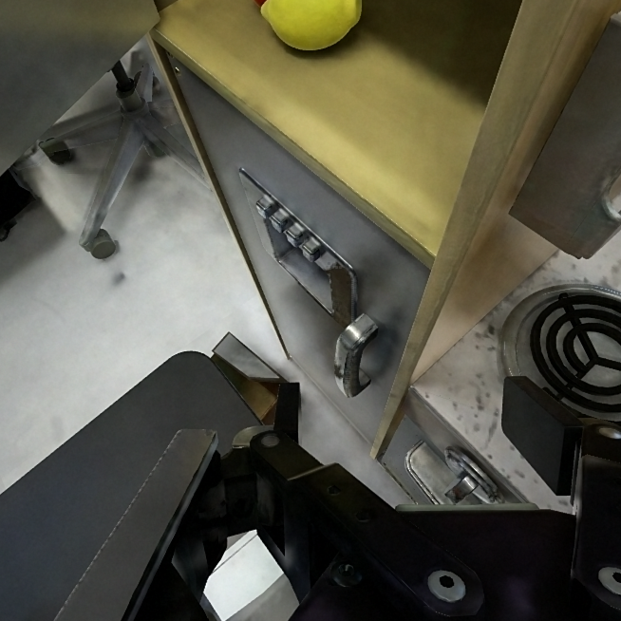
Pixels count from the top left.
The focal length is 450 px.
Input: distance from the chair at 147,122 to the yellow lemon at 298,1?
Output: 95.9 cm
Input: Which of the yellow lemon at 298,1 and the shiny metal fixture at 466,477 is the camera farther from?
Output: the shiny metal fixture
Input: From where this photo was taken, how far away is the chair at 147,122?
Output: 105.8 cm
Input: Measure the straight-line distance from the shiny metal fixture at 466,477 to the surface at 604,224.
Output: 27.0 cm
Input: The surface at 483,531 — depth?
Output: 8.5 cm
